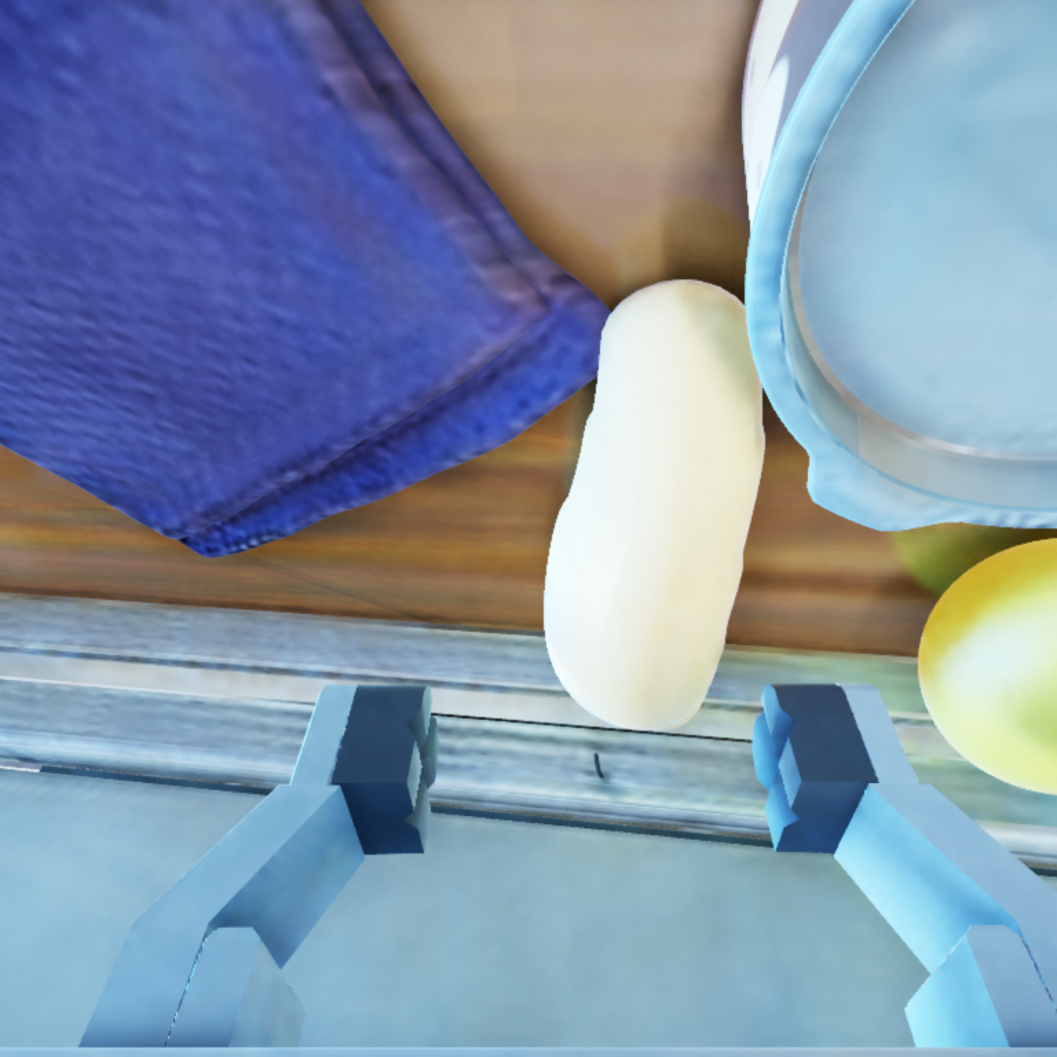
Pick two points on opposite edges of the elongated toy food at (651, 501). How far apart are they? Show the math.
Real size ~ 2.6 cm
Edges: (572, 482), (750, 525)
Size in pixels = sqrt((750 - 572)**2 + (525 - 482)**2) = 183 px
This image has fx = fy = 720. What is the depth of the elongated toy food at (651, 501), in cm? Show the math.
Depth = focal length * real size / size in pixels = 720 * 2.6 / 183 = 10.2 cm
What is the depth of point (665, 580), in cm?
10.1
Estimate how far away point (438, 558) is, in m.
0.15
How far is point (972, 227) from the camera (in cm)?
5.9
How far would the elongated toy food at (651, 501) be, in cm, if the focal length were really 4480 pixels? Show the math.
Depth = focal length * real size / size in pixels = 4480 * 2.6 / 183 = 63.7 cm
